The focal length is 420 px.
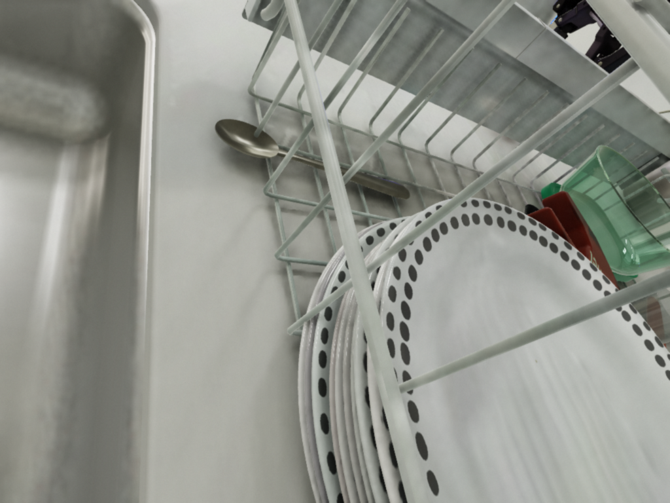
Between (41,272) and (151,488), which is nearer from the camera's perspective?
(151,488)

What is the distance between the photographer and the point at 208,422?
17.9 centimetres

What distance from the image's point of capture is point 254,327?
0.701 feet

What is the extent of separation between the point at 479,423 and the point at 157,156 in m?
0.213

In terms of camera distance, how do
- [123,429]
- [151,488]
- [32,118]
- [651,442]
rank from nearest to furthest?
[151,488]
[123,429]
[651,442]
[32,118]

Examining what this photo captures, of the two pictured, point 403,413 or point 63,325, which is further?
point 63,325

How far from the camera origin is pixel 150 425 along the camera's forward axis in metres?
0.168

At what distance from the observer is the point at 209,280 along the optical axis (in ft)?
0.701

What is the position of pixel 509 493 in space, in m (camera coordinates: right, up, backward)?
(0.071, -0.098, -0.170)

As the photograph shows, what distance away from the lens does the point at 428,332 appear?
185 millimetres

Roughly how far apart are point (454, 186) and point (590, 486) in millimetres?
271

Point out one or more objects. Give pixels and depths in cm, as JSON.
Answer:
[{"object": "steel spoon", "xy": [267, 145], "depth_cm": 27.4}, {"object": "white wire dish rack", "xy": [557, 100], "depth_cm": 42.1}]

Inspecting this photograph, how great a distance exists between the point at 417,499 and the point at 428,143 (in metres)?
0.365

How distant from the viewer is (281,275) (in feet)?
0.786

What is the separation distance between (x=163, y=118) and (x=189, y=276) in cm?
10.6

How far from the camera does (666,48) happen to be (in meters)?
0.075

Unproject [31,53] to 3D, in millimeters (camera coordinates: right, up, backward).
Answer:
(-245, 160, -340)

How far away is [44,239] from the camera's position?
320 millimetres
